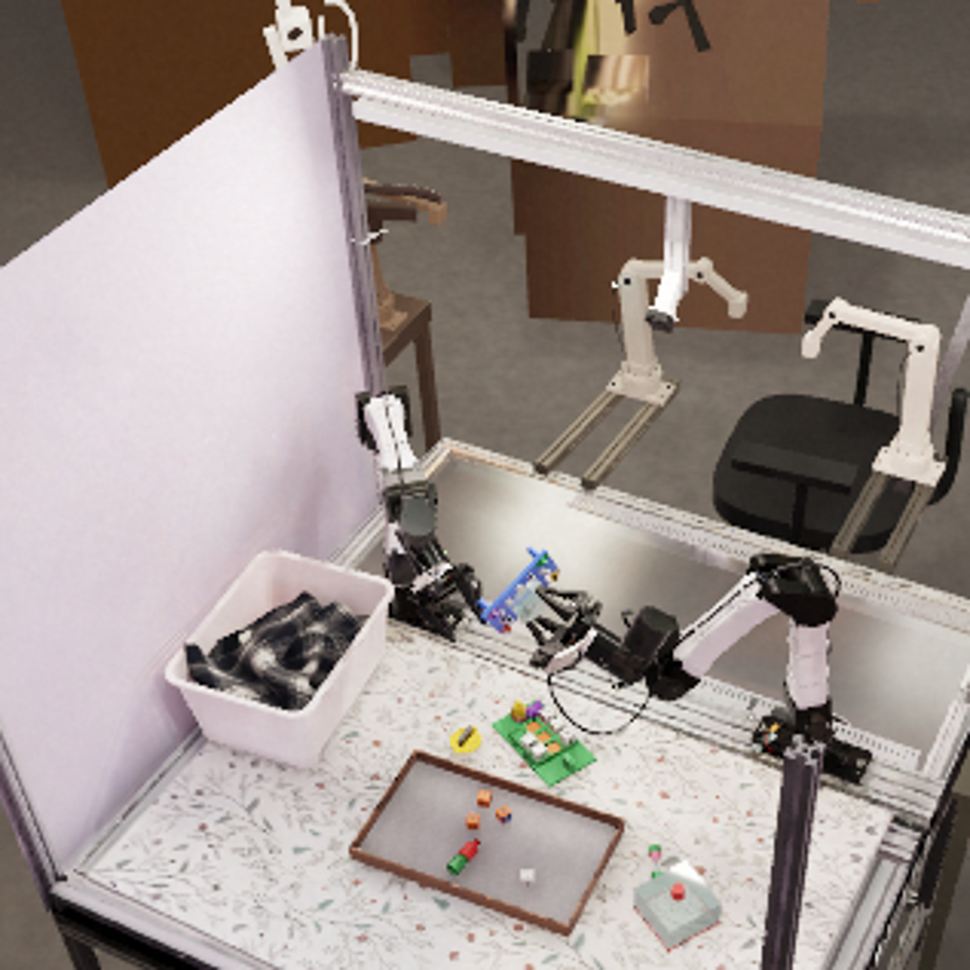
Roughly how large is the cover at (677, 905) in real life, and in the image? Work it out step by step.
Physical size ≈ 11.2 cm
Endpoints: (646, 923), (709, 887)
Size in pixels = √((709 - 646)² + (923 - 887)²) = 73 px
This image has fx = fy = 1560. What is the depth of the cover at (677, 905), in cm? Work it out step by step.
Depth = focal length × physical size / size in pixels = 1560 × 11.2 / 73 = 239.3 cm
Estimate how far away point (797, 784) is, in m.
1.49
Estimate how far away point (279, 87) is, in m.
2.42
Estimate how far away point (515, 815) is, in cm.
258.6
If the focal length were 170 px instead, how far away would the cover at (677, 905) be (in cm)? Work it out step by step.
Depth = focal length × physical size / size in pixels = 170 × 11.2 / 73 = 26.1 cm
